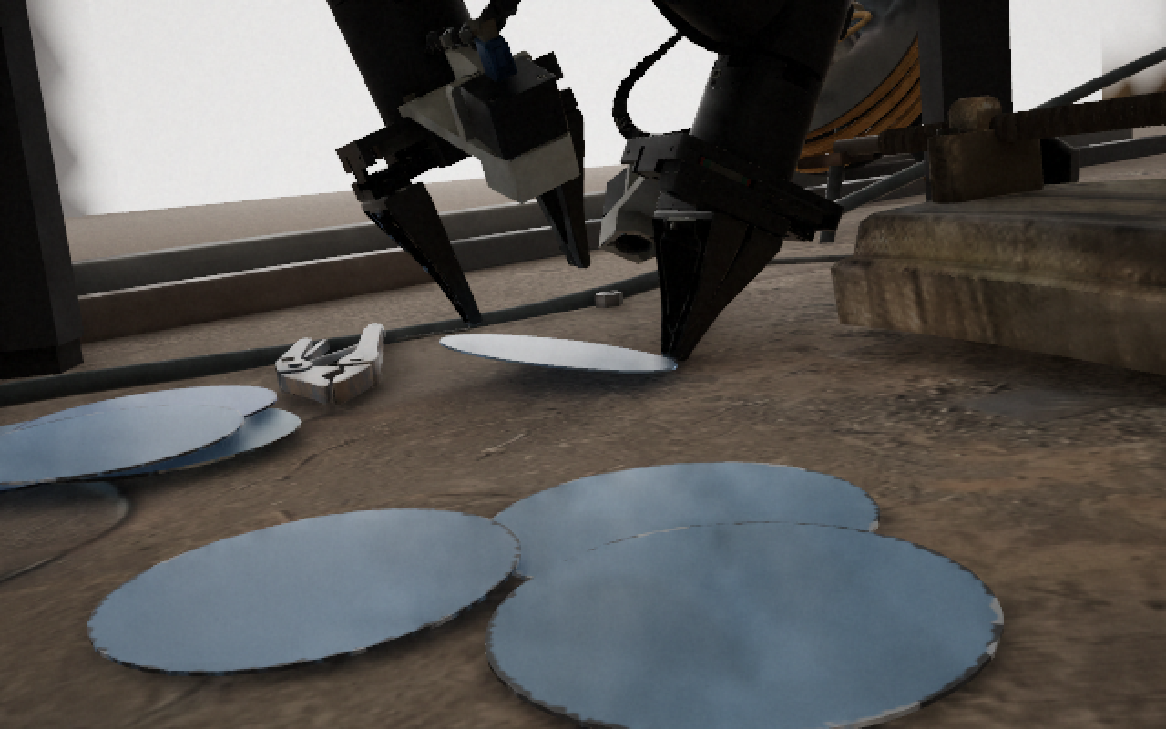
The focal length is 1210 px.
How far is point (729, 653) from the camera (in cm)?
26.3
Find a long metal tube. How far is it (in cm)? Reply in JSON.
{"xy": [208, 297], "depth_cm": 96.7}
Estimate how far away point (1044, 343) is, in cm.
47.9
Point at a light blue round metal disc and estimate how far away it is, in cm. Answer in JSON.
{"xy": [602, 356], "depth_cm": 59.6}
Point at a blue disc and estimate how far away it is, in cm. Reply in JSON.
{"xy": [308, 565], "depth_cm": 34.7}
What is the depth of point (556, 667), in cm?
26.4
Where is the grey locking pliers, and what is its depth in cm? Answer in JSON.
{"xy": [348, 378], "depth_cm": 58.6}
